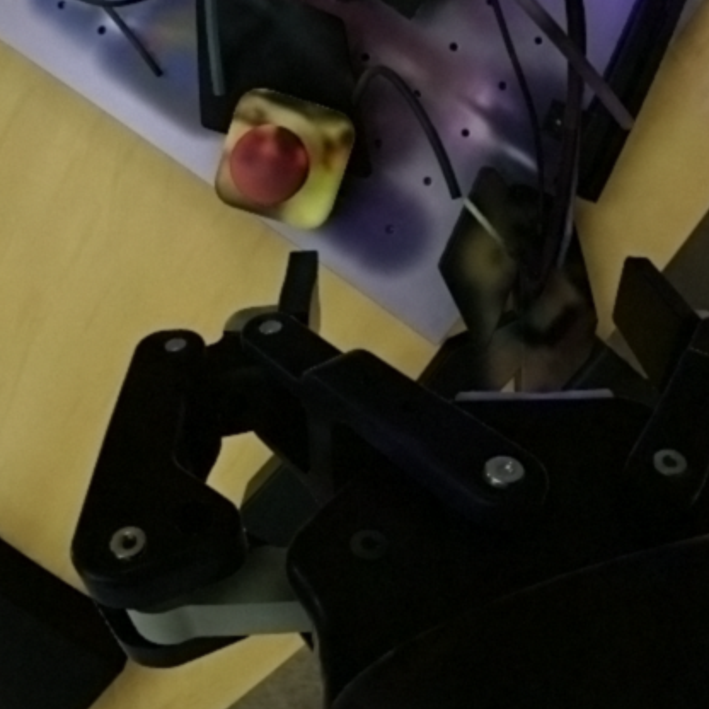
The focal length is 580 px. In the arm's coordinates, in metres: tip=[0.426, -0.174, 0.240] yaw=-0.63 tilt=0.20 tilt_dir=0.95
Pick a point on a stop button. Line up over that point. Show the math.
Stop button: at (268, 178)
Where the gripper would land: (408, 190)
Gap right in the picture ≈ -0.076 m
Gap up in the picture ≈ 0.016 m
Picture right, in the arm's axes = (cos(yaw), sin(yaw)) = (cos(-0.63), sin(-0.63)) = (0.808, -0.589)
Picture up, in the arm's axes = (-sin(yaw), cos(yaw)) = (0.589, 0.808)
Move = gap right * picture right + gap up * picture up = -0.076 * (0.808, -0.589) + 0.016 * (0.589, 0.808) = (-0.052, 0.058) m
New position = tip + move = (0.426, -0.174) + (-0.052, 0.058) = (0.374, -0.116) m
Length of the move = sqrt((-0.052)^2 + 0.058^2) = 0.078 m
Already lined up (within 0.02 m)? 0.078 >= 0.02, so no
